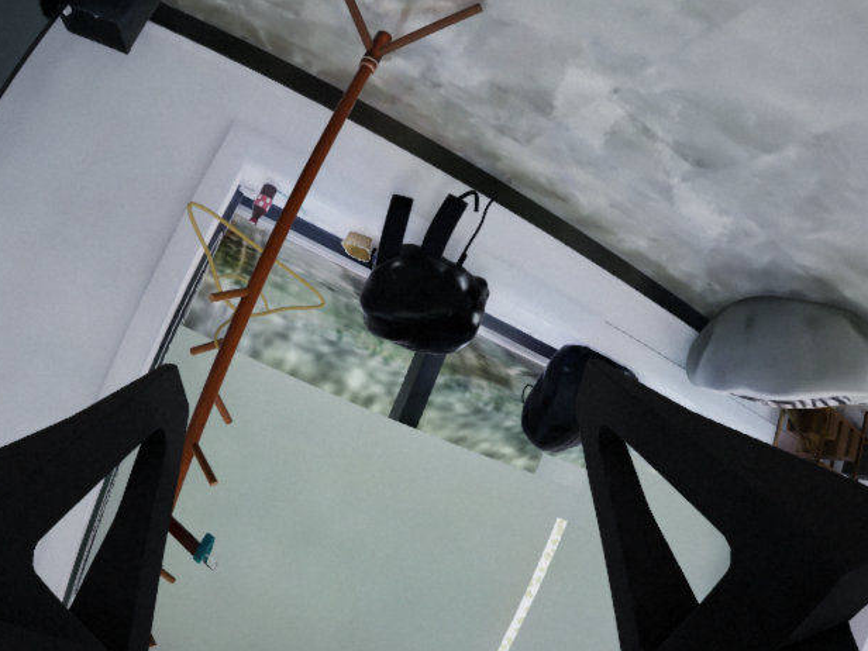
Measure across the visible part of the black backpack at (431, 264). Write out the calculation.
Real size ≈ 51.6 cm
Edge pixels: (412, 350), (448, 193)
Size in the image = √((448 − 412)² + (350 − 193)²) = 161 px
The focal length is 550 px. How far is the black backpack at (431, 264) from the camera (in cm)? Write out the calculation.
Depth = focal length × real size / size in the image = 550 × 51.6 / 161 = 176.3 cm
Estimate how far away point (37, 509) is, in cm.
6.0
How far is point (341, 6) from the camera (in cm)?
134.9
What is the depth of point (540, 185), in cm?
183.2
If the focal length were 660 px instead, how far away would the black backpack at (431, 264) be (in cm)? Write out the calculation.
Depth = focal length × real size / size in the image = 660 × 51.6 / 161 = 211.5 cm
